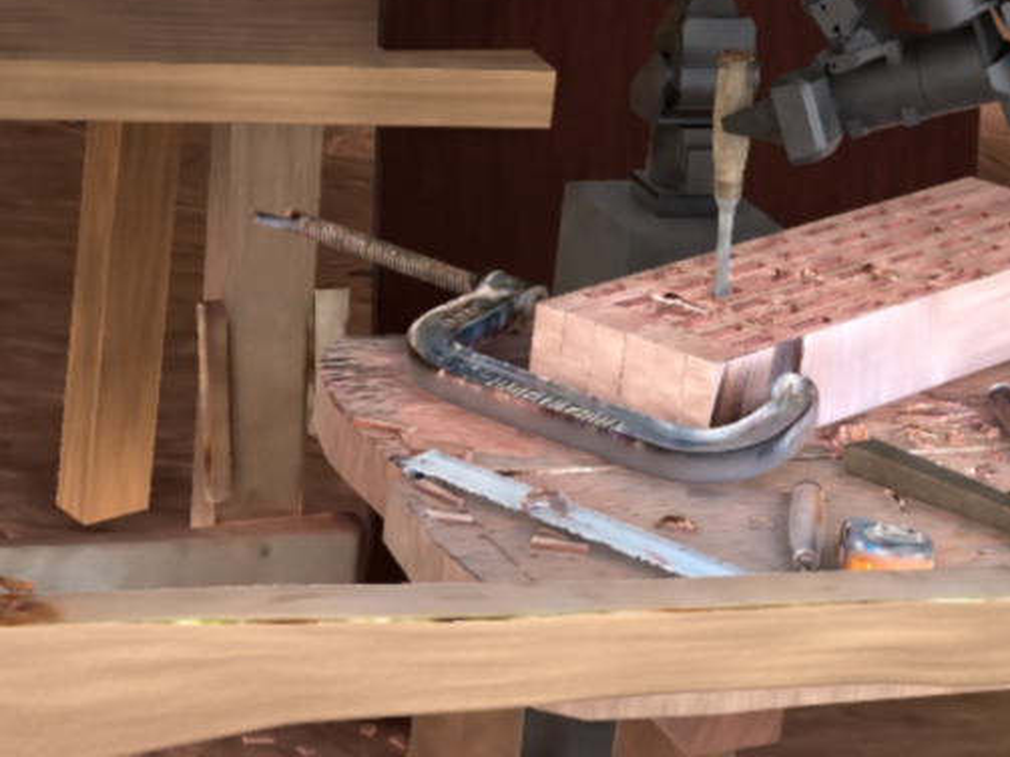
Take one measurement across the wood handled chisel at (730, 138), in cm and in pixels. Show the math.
True span ≈ 18.3 cm
Opposite edges: (722, 297), (736, 48)
Span in the image = √((736 − 722)² + (297 − 48)²) = 249 px
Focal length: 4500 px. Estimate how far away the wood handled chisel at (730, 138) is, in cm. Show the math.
Depth = focal length × true span ÷ span in the image = 4500 × 18.3 ÷ 249 = 330.7 cm
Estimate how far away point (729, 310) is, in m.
3.183
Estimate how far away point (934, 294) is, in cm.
328.0
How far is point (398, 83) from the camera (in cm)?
414.4
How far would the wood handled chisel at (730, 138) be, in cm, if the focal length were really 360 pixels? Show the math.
Depth = focal length × true span ÷ span in the image = 360 × 18.3 ÷ 249 = 26.5 cm
